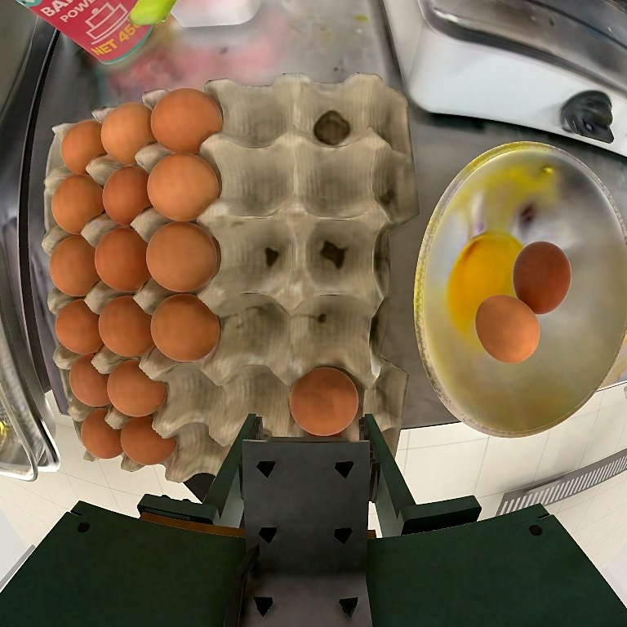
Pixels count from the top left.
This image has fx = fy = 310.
Query: how far past the spot at (291,153) is the spot at (206,465), depth-wise
Use a full sentence.
Result: Measured from the camera, the spot at (206,465) sits behind the spot at (291,153) by 2.5 inches.
Query: How far from the dark brown egg at (547,273) is the spot at (96,160)? Use a full sentence.
Result: The dark brown egg at (547,273) lies at a distance from the spot at (96,160) of about 12.8 inches.
Query: Looking at this photo, what's the depth of the dark brown egg at (547,273)? Use a full sentence.
Result: Measured from the camera, the dark brown egg at (547,273) is 6.5 inches away.
